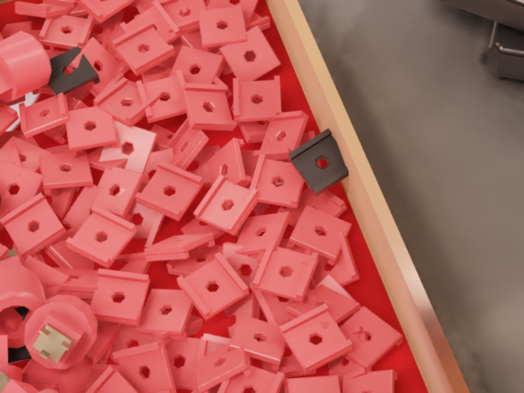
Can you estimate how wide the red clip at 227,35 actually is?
14 mm.
